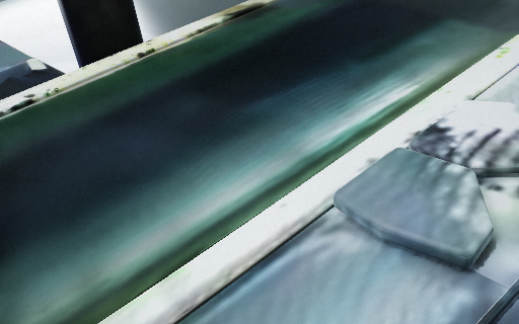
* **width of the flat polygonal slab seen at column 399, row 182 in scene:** 122 millimeters
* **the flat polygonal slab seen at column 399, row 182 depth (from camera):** 472 millimeters
